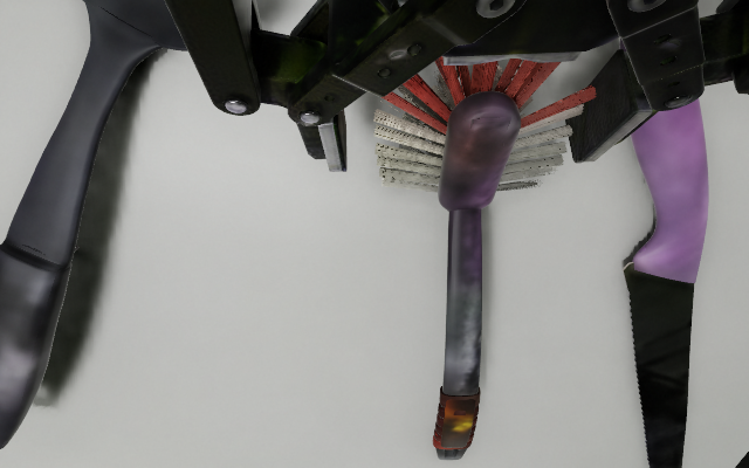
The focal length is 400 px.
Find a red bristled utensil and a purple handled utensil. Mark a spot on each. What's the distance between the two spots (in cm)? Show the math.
Red bristled utensil: pixel (465, 144), depth ≈ 13.6 cm
Purple handled utensil: pixel (677, 240), depth ≈ 19.8 cm
Offset in the image plane ≈ 12.3 cm
Depth offset = 19.8 - 13.6 = 6.2 cm
Distance = sqrt(offset in the image plane^2 + depth offset^2) = sqrt(12.3^2 + 6.2^2) = 13.8 cm
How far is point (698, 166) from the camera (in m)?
0.178
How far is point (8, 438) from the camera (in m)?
0.225
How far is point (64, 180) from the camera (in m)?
0.173
